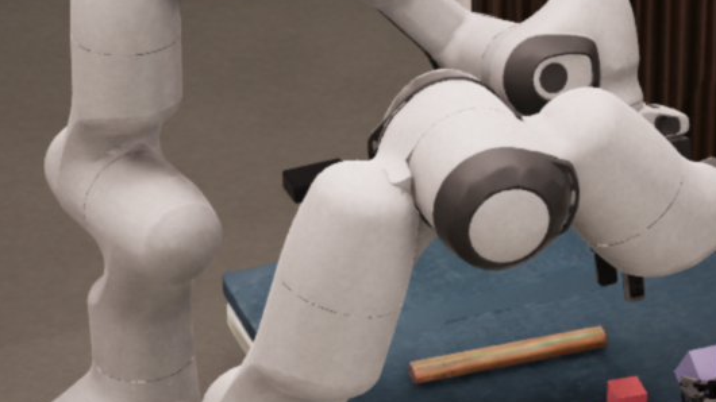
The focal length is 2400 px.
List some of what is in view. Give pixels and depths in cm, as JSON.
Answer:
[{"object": "wooden stick", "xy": [541, 348], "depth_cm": 280.8}, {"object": "pinkish-red cube", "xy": [628, 391], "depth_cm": 270.5}]

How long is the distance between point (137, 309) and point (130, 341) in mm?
48

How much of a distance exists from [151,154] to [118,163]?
0.136 feet

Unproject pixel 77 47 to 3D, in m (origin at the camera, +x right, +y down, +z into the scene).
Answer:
(-0.277, -0.152, 2.375)

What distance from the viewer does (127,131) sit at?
7.906 ft

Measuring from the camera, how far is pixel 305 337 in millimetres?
1977

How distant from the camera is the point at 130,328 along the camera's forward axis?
2511mm

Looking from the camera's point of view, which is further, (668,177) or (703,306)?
(703,306)

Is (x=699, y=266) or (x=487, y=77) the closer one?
(x=487, y=77)

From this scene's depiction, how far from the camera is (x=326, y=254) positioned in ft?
6.396

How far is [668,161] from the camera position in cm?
200.2

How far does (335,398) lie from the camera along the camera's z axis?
201.0 centimetres

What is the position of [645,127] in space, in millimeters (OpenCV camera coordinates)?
(239, -61, 1997)

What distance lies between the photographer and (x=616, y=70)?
2.519m

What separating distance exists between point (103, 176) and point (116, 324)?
166 mm

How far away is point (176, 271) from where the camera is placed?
240.8 centimetres

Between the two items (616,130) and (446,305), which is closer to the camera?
(616,130)

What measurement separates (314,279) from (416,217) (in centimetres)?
9.9
